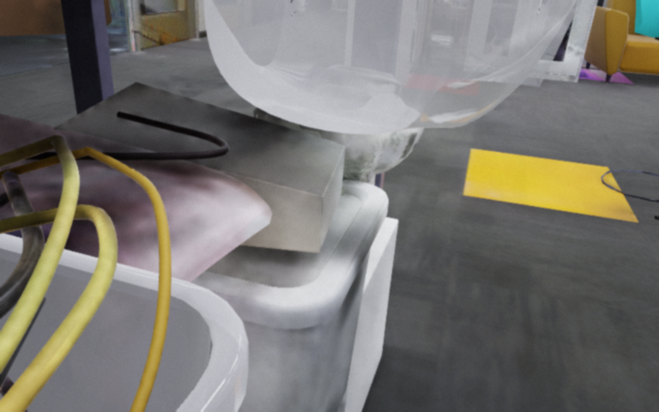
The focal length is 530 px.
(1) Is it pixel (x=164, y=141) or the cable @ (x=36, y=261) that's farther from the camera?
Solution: Pixel (x=164, y=141) is the farther one.
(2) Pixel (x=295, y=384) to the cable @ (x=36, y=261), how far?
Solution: 33.7 cm or so.
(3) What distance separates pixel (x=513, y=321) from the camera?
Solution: Approximately 129.5 cm.
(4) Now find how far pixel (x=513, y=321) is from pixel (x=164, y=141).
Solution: That's roughly 106.6 cm.
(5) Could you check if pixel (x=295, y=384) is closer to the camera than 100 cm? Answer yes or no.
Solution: Yes.
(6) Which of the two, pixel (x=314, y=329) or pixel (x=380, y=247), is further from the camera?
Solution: That would be pixel (x=380, y=247).
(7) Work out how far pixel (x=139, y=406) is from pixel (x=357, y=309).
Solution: Looks like 53.0 cm.
